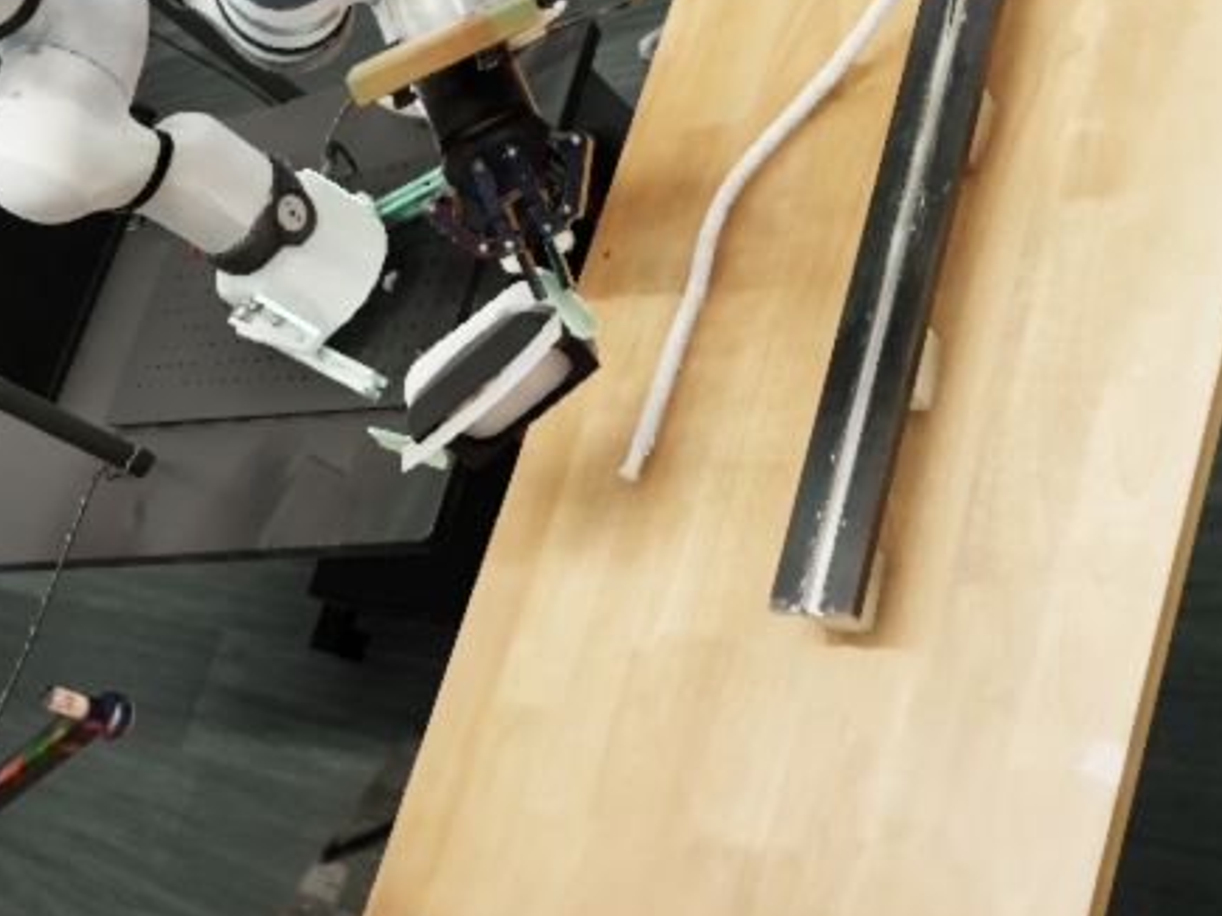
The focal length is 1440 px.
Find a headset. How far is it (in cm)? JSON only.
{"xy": [445, 394], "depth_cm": 109.3}
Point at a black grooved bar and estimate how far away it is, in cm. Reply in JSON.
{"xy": [869, 369], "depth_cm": 103.7}
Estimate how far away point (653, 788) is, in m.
1.089
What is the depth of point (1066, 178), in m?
1.046
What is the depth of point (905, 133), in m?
1.082
